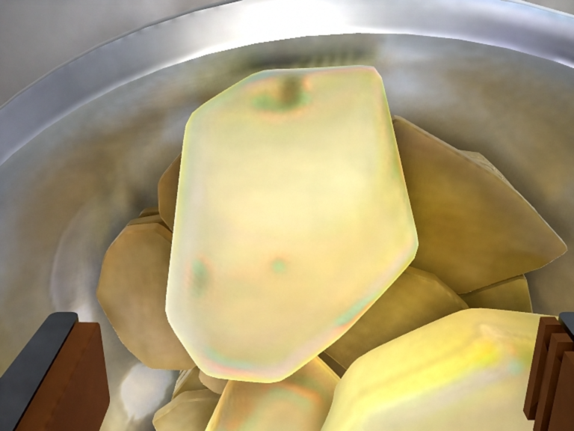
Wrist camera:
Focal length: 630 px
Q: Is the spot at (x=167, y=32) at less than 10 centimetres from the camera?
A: yes
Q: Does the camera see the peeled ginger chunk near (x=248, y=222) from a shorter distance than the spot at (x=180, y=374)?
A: yes
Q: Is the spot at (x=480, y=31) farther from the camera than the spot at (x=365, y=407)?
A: no
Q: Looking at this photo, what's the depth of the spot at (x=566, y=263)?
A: 15.8 centimetres
